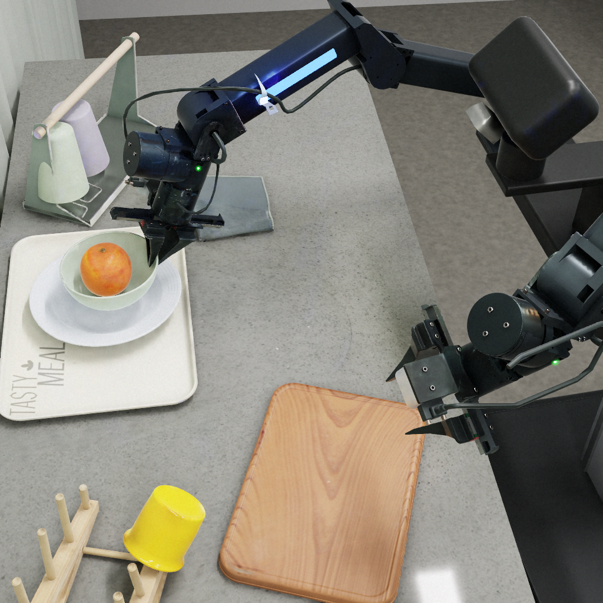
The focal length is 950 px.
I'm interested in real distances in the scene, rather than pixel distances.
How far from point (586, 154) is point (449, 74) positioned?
0.757 ft

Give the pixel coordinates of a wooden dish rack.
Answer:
(72, 544)

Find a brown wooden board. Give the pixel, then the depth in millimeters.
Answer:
[289, 514], 1180 millimeters

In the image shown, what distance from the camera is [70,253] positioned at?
4.575 feet

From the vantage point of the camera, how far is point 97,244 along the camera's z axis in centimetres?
137.5

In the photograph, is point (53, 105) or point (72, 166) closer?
point (72, 166)

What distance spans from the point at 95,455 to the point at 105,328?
0.226m

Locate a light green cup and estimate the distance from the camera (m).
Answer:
(66,182), 1.552 m

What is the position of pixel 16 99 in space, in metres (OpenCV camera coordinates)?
(-0.585, -0.415, 1.956)

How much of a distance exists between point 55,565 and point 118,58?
2.986 feet

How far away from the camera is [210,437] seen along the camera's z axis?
4.212ft

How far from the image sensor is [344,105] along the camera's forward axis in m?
1.869

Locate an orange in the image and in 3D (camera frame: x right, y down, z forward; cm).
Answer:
(105, 272), at (-27.8, -4.1, 135.1)

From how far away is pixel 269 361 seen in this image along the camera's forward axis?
4.537ft

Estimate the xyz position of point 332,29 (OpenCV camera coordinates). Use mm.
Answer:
(40, -356, 1245)

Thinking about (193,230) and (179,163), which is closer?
(179,163)

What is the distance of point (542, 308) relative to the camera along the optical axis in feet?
3.006

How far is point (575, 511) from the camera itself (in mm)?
1839

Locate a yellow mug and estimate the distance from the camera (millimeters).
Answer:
(166, 547), 1068 millimeters

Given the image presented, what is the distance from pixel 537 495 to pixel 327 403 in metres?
0.742

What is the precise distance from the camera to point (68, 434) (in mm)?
1283

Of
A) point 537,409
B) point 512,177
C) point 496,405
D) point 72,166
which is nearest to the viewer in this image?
point 496,405
